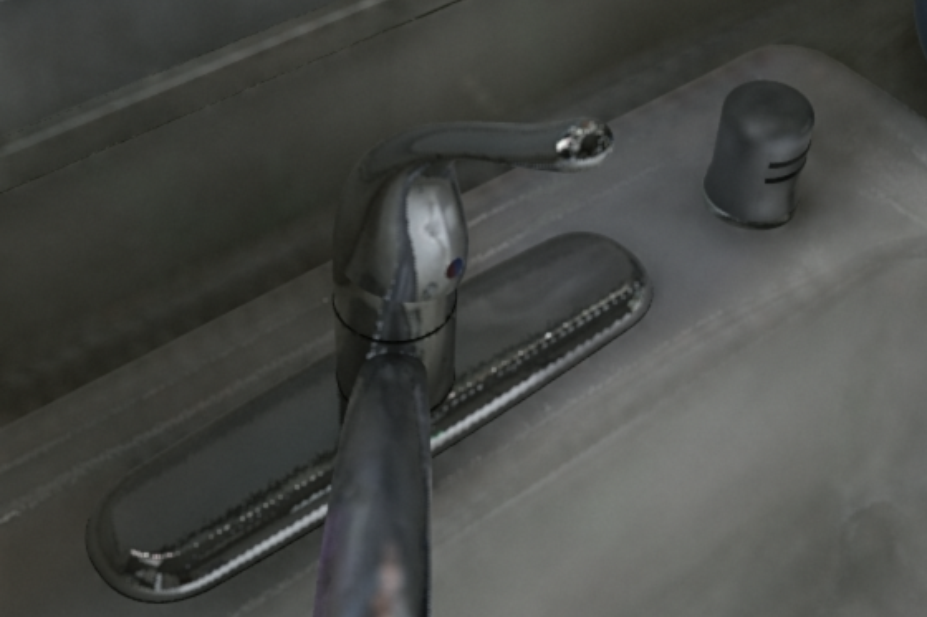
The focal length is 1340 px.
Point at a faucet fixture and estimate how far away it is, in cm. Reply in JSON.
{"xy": [408, 230], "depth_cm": 43.5}
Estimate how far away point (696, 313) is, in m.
0.576
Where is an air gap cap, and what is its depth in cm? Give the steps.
Position in the image: (762, 119)
Edge pixels: (741, 228), (778, 82)
Span in pixels = sqrt((778 - 741)^2 + (228 - 82)^2) = 151 px
Physical span ≈ 6.7 cm
Depth = focal length * physical span / span in pixels = 1340 * 6.7 / 151 = 59.5 cm
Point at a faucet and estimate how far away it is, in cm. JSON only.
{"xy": [211, 528], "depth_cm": 47.2}
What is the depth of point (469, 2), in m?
0.582
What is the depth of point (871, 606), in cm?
70.4
